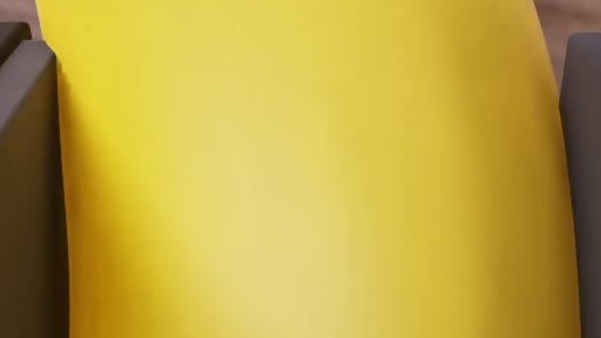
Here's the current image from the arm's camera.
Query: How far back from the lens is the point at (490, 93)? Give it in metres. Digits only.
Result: 0.052
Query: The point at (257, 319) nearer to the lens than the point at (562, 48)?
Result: yes
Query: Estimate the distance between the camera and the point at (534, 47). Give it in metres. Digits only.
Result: 0.059
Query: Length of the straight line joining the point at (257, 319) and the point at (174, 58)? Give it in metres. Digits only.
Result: 0.016
